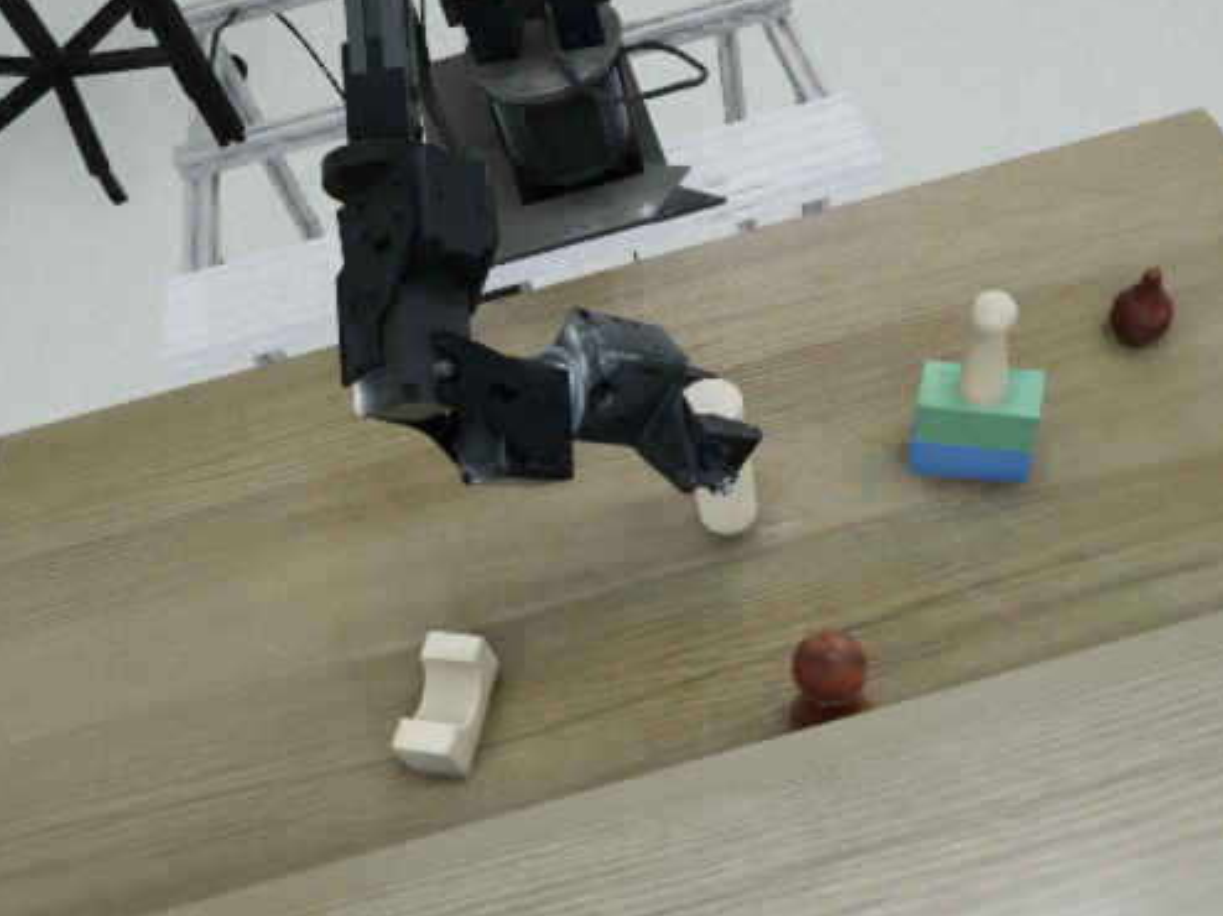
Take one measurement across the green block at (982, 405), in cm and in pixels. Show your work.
Real size ≈ 5.8 cm
Opposite edges: (916, 398), (1039, 412)
Apparent size = √((1039 - 916)² + (412 - 398)²) = 124 px
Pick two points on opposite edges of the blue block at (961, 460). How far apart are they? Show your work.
Real size ≈ 6.1 cm
Opposite edges: (908, 448), (1026, 475)
Apparent size = √((1026 - 908)² + (475 - 448)²) = 121 px
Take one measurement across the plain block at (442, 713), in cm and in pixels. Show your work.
Real size ≈ 6.7 cm
Opposite edges: (426, 772), (465, 633)
Apparent size = √((465 - 426)² + (772 - 633)²) = 144 px
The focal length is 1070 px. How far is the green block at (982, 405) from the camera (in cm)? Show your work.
Depth = focal length × real size / apparent size = 1070 × 5.8 / 124 = 50.0 cm
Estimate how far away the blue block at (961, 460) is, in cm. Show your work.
Depth = focal length × real size / apparent size = 1070 × 6.1 / 121 = 53.9 cm
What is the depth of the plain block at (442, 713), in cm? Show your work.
Depth = focal length × real size / apparent size = 1070 × 6.7 / 144 = 49.8 cm
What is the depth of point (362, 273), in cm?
37.1
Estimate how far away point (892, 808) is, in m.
0.343
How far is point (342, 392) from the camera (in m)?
0.663
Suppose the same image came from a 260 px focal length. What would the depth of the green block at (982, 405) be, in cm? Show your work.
Depth = focal length × real size / apparent size = 260 × 5.8 / 124 = 12.2 cm
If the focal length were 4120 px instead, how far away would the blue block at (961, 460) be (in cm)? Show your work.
Depth = focal length × real size / apparent size = 4120 × 6.1 / 121 = 207.7 cm
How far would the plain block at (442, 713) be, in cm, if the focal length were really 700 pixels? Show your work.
Depth = focal length × real size / apparent size = 700 × 6.7 / 144 = 32.6 cm
